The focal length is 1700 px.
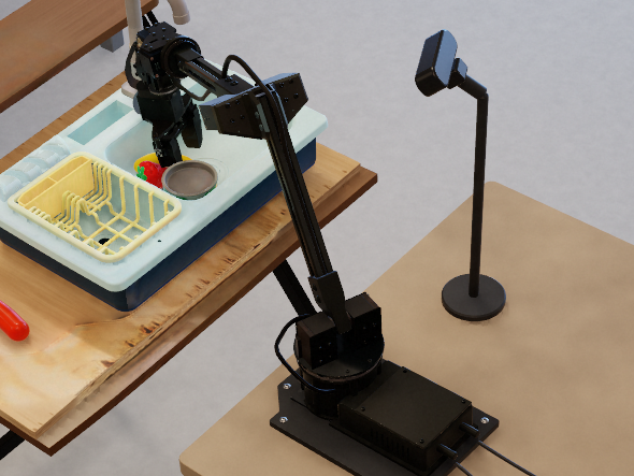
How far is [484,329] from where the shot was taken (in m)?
1.994

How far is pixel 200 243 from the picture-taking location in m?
2.049

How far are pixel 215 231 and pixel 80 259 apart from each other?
0.188 meters

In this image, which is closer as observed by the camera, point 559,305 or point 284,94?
point 284,94

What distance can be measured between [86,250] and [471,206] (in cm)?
50.4

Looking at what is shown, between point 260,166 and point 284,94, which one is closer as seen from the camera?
point 284,94

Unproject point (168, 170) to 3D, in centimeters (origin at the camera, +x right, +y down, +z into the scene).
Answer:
(-18.2, -8.3, 208.2)

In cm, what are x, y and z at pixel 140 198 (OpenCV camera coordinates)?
(-21.5, -4.9, 206.7)

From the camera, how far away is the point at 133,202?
2.080 metres

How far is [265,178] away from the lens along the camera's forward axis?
6.913 ft

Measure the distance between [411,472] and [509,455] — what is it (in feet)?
0.372

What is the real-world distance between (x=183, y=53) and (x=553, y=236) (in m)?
0.514

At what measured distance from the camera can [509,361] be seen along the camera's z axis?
195.4 centimetres

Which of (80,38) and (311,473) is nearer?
(311,473)

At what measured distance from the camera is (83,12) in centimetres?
231.4

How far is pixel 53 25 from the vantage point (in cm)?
229.4

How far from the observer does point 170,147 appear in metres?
2.082
